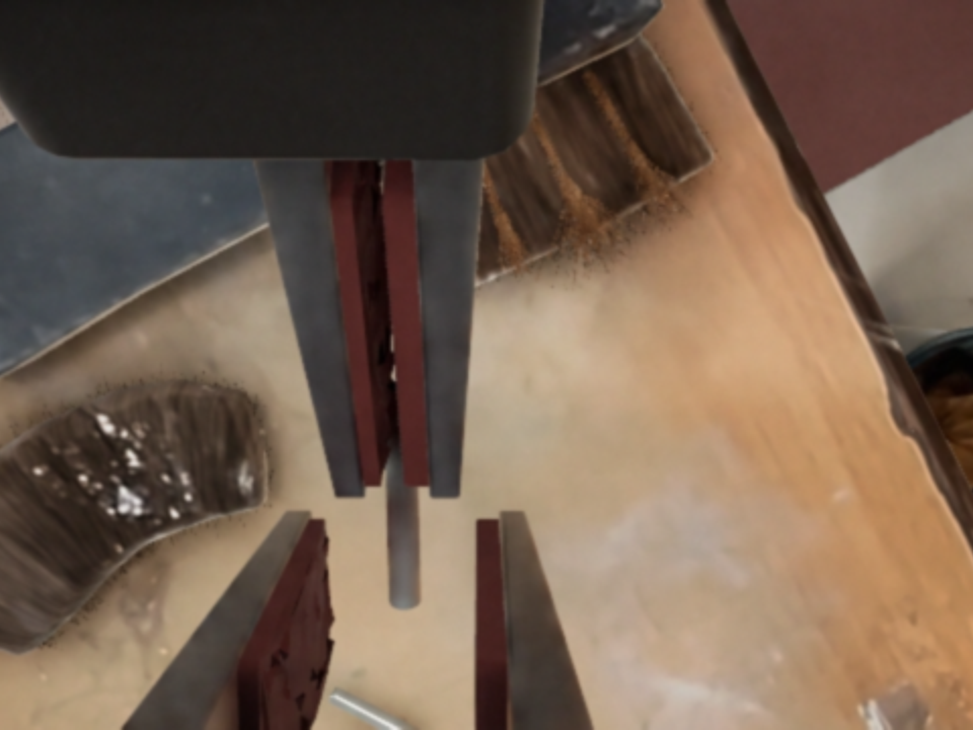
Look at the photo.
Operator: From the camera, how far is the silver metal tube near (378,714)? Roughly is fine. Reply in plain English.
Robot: The depth is 25cm.
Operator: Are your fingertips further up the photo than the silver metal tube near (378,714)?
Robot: Yes.
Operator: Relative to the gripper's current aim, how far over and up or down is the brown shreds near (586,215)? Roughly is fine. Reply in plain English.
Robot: The offset is 3cm to the right and 5cm up.
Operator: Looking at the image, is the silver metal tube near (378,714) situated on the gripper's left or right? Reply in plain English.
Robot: Left!
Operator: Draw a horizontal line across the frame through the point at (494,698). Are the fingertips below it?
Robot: No.
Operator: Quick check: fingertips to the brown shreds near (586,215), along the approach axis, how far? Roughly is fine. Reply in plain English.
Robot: Close to 9cm.
